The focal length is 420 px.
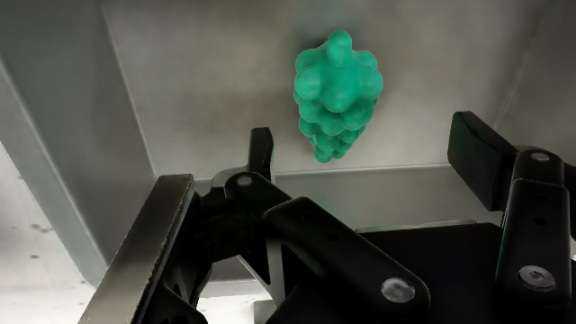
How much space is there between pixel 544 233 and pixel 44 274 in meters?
0.212

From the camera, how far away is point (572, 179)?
118mm

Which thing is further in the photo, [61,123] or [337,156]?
[337,156]

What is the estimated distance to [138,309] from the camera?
76 millimetres

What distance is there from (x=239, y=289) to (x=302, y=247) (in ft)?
0.473

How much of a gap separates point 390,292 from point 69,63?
150 mm

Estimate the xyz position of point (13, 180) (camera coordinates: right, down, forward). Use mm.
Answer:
(-106, 7, 161)

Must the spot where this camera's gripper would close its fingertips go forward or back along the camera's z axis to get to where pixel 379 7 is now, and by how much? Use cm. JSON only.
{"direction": "forward", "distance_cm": 2.3}

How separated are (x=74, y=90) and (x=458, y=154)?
0.152 m

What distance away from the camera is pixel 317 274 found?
8.6 centimetres

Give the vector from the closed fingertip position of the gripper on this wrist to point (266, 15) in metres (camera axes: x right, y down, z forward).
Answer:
(-0.038, -0.055, 0.022)

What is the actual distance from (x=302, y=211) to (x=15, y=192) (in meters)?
0.132

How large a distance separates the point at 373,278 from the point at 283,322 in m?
0.019

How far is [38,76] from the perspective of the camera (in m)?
0.144

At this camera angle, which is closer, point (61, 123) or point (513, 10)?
point (61, 123)

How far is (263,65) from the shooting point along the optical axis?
0.686ft

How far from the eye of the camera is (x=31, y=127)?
0.471ft

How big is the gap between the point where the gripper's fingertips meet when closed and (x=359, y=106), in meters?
0.015

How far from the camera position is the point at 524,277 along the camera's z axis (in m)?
0.075

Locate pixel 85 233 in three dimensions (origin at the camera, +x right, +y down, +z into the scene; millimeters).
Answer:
(-89, 31, 182)

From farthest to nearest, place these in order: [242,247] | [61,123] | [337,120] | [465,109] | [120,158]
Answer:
[465,109], [120,158], [337,120], [61,123], [242,247]

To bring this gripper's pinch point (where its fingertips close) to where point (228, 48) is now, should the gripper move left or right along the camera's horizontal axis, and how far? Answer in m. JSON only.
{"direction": "left", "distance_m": 0.057}

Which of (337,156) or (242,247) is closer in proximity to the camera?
(242,247)

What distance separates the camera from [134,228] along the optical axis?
0.095m

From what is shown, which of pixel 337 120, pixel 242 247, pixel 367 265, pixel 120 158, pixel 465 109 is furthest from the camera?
pixel 465 109

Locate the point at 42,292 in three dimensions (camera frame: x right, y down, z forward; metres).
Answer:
(-0.126, 0.067, 0.214)

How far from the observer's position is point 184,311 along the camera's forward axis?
7.8cm
